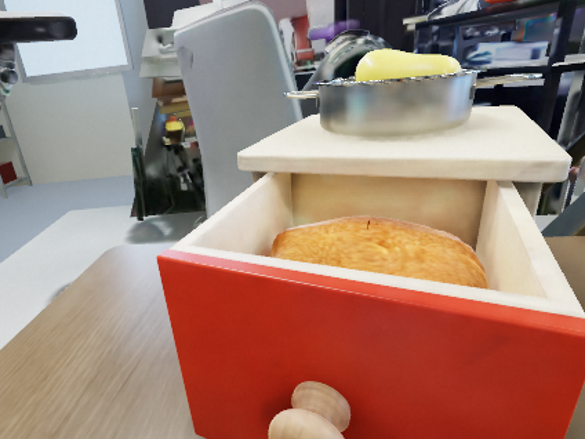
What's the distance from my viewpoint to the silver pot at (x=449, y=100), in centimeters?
20.2
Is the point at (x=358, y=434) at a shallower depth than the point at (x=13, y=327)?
Yes.
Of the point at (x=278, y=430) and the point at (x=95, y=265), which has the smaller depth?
point at (x=278, y=430)
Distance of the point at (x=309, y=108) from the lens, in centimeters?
90.5
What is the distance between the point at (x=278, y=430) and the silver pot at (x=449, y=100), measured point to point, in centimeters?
18.0
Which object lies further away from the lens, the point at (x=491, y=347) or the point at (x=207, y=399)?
point at (x=207, y=399)
